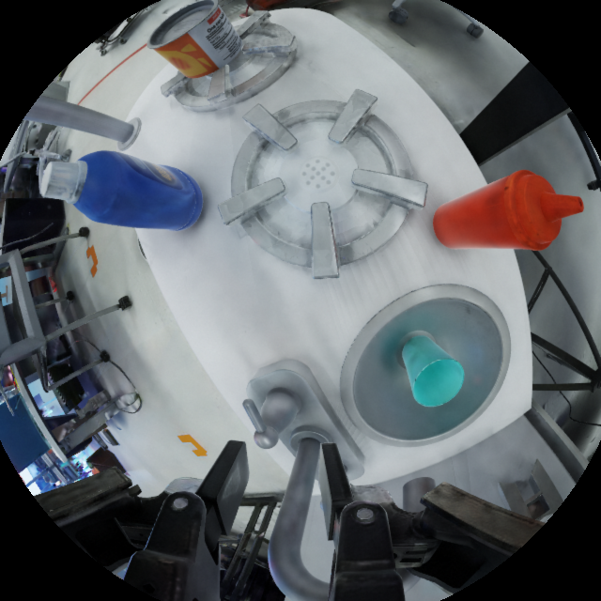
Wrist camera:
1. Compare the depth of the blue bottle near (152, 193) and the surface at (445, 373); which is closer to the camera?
Closer: the blue bottle near (152, 193)
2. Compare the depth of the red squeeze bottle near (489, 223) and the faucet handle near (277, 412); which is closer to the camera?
Closer: the red squeeze bottle
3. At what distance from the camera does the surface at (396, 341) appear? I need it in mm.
It's roughly 223 millimetres from the lens.
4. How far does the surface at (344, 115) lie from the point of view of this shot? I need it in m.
Roughly 0.112 metres.
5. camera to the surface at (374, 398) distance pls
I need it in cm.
Approximately 20.9 centimetres.
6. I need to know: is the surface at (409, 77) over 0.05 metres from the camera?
Yes.
